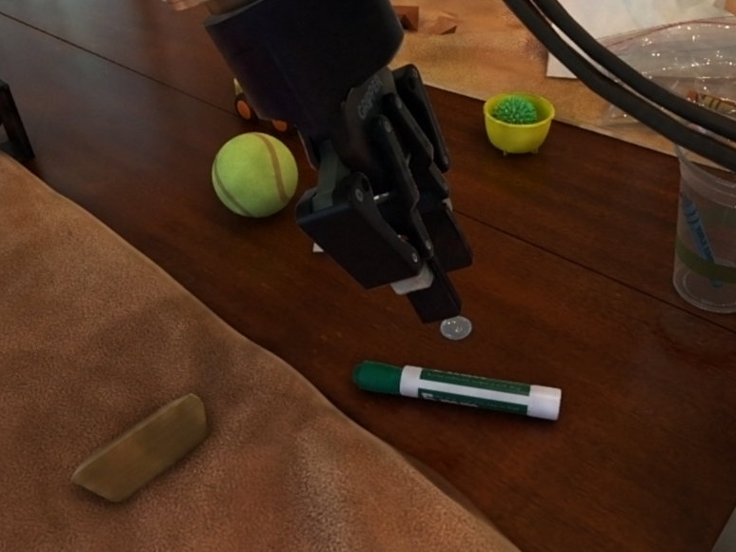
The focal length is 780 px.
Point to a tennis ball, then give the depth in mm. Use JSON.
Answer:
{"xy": [251, 174], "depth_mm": 567}

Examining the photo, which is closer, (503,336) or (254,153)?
(503,336)

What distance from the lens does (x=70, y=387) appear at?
0.473 m

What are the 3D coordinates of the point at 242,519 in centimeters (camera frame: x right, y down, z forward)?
(-6.3, 12.1, 39.5)

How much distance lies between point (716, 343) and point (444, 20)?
0.475m

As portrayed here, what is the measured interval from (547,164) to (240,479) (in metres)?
0.380

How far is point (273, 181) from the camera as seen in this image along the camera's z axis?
0.573 metres

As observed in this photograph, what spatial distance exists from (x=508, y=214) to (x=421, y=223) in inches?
9.98

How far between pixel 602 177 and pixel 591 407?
249 millimetres

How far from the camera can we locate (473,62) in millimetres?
786

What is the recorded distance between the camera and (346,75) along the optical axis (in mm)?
313

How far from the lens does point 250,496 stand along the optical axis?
405 millimetres

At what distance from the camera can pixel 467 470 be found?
421mm

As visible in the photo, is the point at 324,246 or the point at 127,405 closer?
the point at 324,246

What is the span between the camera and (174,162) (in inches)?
26.78

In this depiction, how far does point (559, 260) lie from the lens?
21.79 inches

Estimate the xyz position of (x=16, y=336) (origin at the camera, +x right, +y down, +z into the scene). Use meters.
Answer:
(-0.224, 0.039, 0.511)

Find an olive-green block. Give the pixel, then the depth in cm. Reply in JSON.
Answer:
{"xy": [164, 443], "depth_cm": 42.5}

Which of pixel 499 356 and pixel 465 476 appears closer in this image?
pixel 465 476
